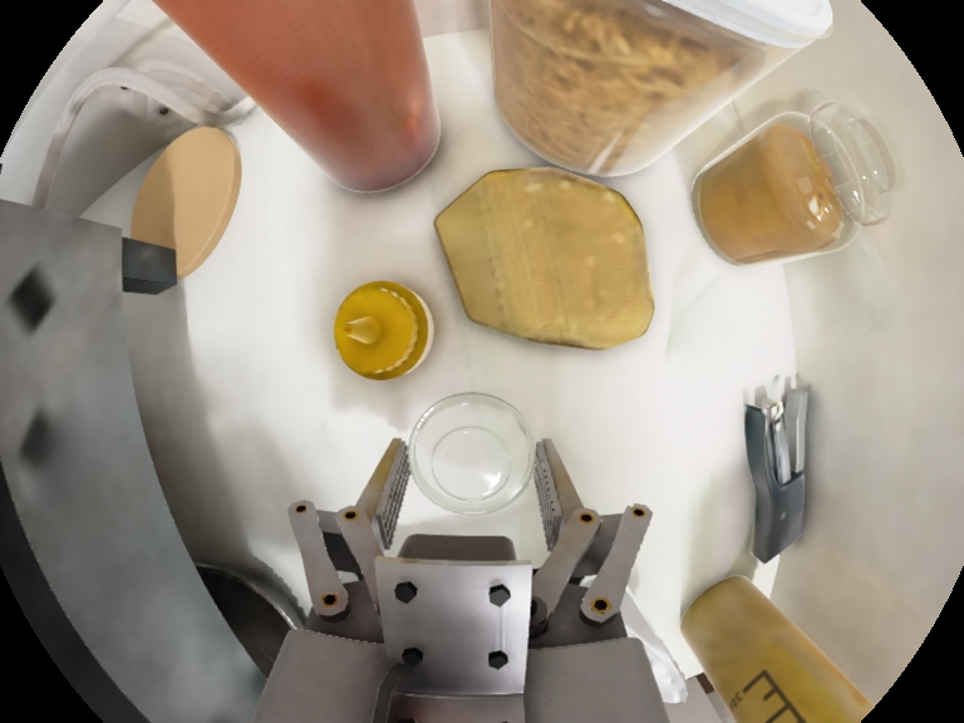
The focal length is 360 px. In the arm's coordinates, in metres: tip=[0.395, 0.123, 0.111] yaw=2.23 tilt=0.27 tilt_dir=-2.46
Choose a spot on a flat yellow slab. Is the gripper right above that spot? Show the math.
Flat yellow slab: at (575, 259)
Spot straight below the gripper: (473, 438)
Gap right in the picture: about 0.058 m
Gap up in the picture: about 0.104 m
Picture right, in the arm's axes = (cos(yaw), sin(yaw)) = (cos(2.23), sin(2.23)) = (-0.612, 0.790)
Picture up, in the arm's axes = (-sin(yaw), cos(yaw)) = (-0.790, -0.612)
Move = gap right * picture right + gap up * picture up = 0.058 * (-0.612, 0.790) + 0.104 * (-0.790, -0.612) = (-0.118, -0.018) m
Target = tip + move = (0.395, 0.123) + (-0.118, -0.018) = (0.277, 0.105) m
Distance to move = sqrt((-0.118)^2 + (-0.018)^2) = 0.119 m
Lined up (within 0.02 m)? 0.119 >= 0.02, so no
